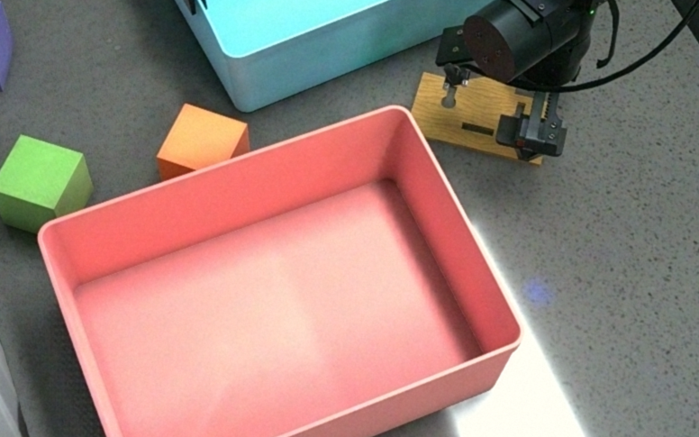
Input: Depth of the pink bin located at (257, 283) from the viewer? Use mm. Leave out the unit.
Output: 1185
Input: Depth of the green block located at (65, 184) from the viewer? Use mm. Leave out the unit.
Output: 1169
Input: Depth of the surface at (296, 158) from the viewer? Use mm. Leave out the unit.
Output: 1161
Input: Depth of the surface at (153, 429) from the viewer? Use mm. Leave out the unit.
Output: 1116
Input: Depth of the surface at (408, 96) from the viewer? Use mm. Leave out the unit.
Output: 1294
Input: Depth of the surface at (286, 394) from the viewer? Use mm. Leave out the unit.
Output: 1133
